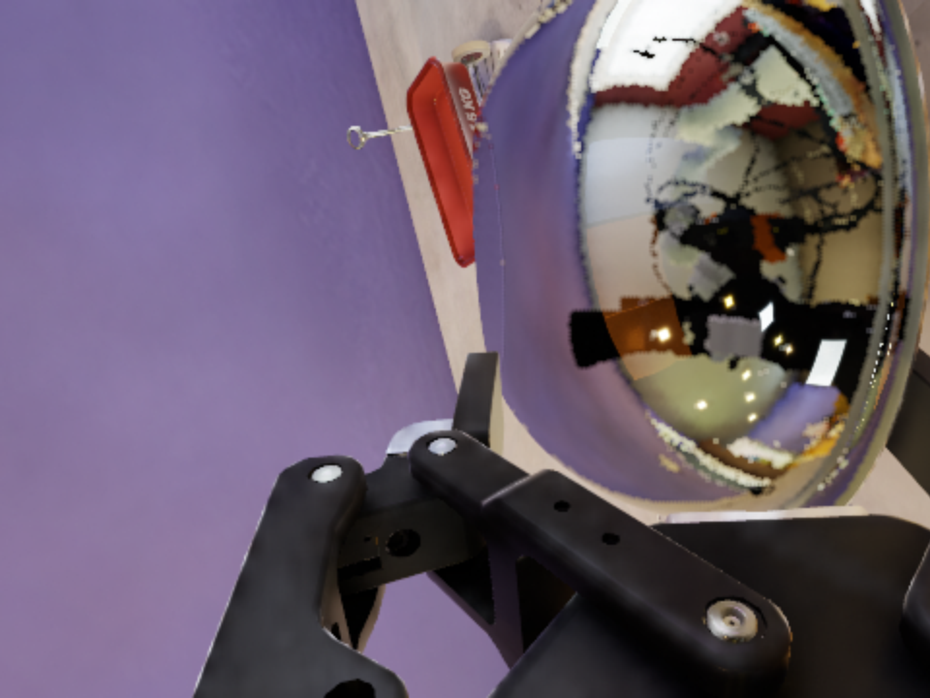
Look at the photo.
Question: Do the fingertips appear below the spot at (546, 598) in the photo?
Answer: No.

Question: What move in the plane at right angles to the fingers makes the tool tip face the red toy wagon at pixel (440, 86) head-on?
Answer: Slide 8.3 cm left and 5.0 cm up.

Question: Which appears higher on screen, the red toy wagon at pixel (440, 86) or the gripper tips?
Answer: The red toy wagon at pixel (440, 86) is higher in the frame.

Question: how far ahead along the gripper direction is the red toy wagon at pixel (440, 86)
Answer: Estimated 23.3 cm.

